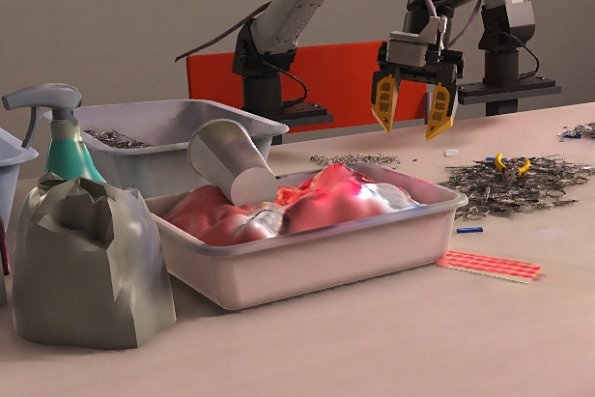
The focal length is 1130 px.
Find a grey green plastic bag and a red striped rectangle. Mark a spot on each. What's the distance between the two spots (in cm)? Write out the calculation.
Grey green plastic bag: pixel (69, 258), depth ~ 95.6 cm
Red striped rectangle: pixel (495, 265), depth ~ 117.6 cm
Difference across the image ~ 37.1 cm
Depth difference = 117.6 - 95.6 = 22.0 cm
Total distance = sqrt(difference across the image**2 + depth difference**2) = sqrt(37.1**2 + 22.0**2) = 43.1 cm
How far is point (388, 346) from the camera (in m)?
0.979
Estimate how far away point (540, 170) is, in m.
1.546
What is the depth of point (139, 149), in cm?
127.9
